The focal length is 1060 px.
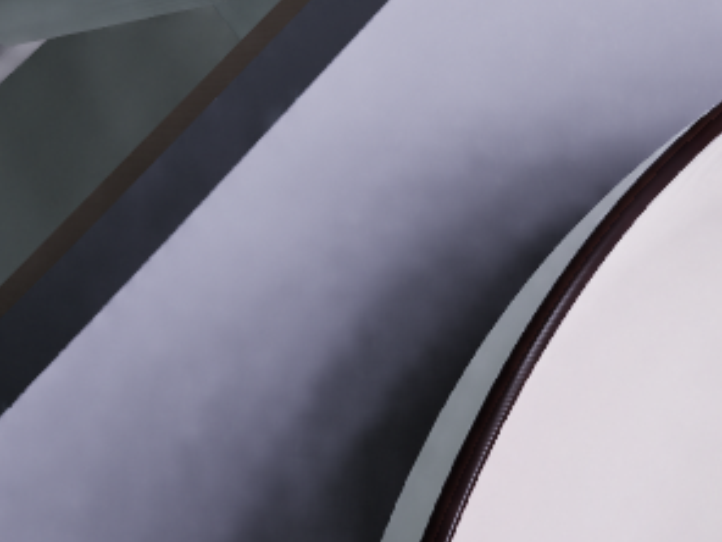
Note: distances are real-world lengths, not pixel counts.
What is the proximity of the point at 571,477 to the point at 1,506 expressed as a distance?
0.065 m

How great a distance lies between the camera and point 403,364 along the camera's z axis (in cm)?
12.0

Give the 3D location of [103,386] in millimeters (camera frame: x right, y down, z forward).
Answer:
(-24, 11, 100)

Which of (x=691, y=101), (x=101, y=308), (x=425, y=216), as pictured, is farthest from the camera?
(x=691, y=101)

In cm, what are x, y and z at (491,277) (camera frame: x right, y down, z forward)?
(1.5, 0.1, 12.6)

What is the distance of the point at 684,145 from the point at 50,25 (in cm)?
56.2

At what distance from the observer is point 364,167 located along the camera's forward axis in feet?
0.373

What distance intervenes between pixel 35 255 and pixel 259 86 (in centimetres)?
3.7

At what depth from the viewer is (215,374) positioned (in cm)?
10.6

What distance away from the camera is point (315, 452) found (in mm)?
114

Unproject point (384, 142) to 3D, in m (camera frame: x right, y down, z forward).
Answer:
(0.003, -0.014, 0.115)

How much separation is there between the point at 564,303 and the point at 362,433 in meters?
0.037

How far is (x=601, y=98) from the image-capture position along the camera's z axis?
13.3 cm

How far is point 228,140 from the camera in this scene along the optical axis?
0.112 metres

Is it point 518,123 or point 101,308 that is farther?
point 518,123

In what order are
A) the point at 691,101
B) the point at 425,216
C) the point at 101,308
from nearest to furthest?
1. the point at 101,308
2. the point at 425,216
3. the point at 691,101

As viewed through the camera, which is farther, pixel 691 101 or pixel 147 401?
pixel 691 101

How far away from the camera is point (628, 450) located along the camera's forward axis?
131 mm

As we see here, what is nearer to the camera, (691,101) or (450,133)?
(450,133)

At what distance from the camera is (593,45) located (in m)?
0.131

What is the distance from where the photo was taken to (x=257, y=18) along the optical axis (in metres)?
0.530

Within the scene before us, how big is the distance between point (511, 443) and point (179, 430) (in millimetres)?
38
